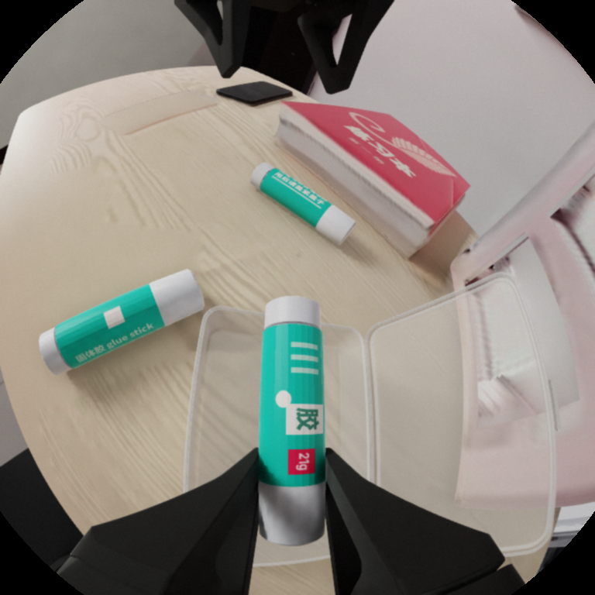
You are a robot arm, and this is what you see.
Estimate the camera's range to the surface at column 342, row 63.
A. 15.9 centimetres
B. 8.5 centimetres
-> B.
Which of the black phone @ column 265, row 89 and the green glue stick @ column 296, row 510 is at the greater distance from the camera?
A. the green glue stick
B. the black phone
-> B.
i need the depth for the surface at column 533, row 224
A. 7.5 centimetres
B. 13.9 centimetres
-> B.
